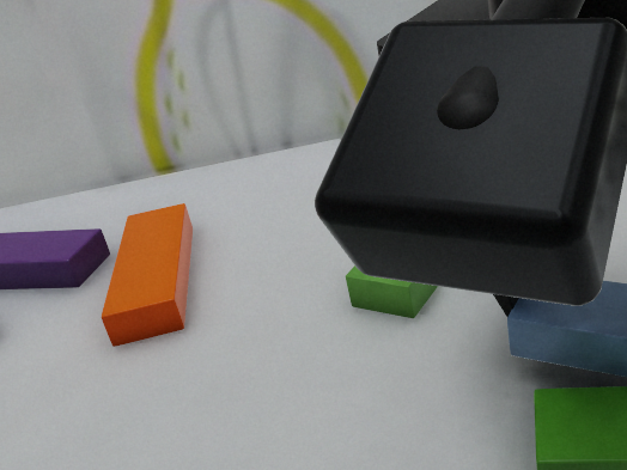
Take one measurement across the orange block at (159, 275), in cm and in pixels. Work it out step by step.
Real size: about 3.1 cm
Endpoints: (112, 271), (188, 278)
Apparent size = sqrt((188 - 112)^2 + (278 - 271)^2) = 76 px
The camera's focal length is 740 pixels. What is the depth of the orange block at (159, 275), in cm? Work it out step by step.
Distance from the camera = focal length * real size / apparent size = 740 * 3.1 / 76 = 30.2 cm
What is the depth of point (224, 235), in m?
0.362
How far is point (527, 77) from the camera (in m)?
0.112
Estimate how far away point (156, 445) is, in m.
0.241
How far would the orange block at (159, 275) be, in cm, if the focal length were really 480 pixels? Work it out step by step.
Distance from the camera = focal length * real size / apparent size = 480 * 3.1 / 76 = 19.6 cm
